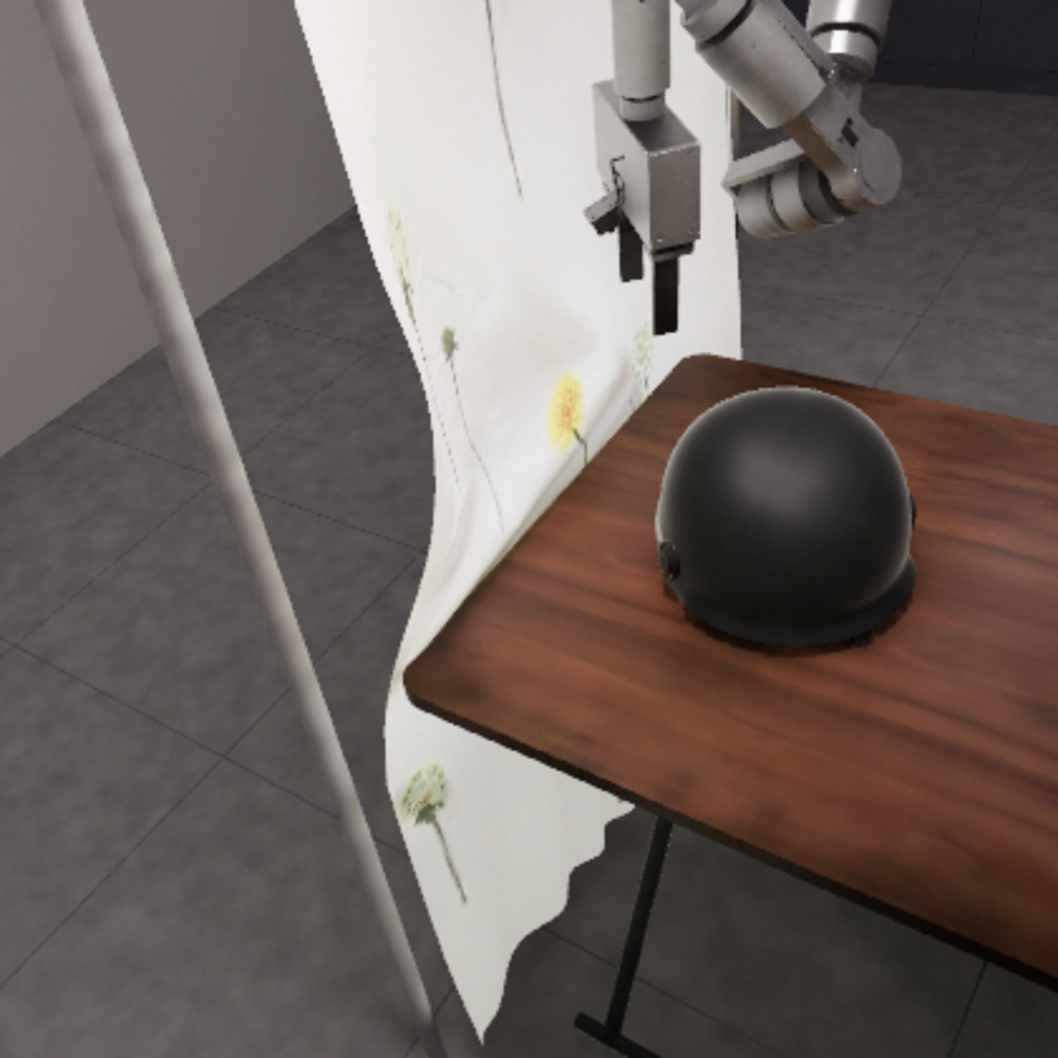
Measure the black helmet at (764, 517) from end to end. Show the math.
Actual size ≈ 22.1 cm
Opposite edges: (654, 517), (916, 517)
Size in pixels = 916 - 654 = 262 px
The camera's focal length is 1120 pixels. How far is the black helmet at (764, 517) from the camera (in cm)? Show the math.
Distance = focal length · actual size / size in pixels = 1120 · 22.1 / 262 = 94.5 cm
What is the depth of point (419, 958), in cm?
162.6
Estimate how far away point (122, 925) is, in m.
1.745
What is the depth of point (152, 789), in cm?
193.7
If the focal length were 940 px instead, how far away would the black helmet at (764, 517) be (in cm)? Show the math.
Distance = focal length · actual size / size in pixels = 940 · 22.1 / 262 = 79.3 cm
